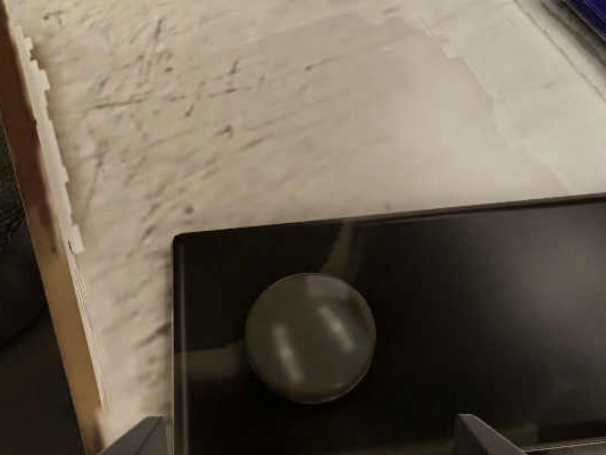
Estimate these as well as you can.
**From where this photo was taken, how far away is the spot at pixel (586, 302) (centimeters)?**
19.0 cm.

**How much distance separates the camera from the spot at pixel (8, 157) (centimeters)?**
115.8 cm.

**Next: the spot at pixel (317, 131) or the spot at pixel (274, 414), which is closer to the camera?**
The spot at pixel (274, 414).

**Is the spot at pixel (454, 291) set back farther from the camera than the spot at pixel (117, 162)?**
No.

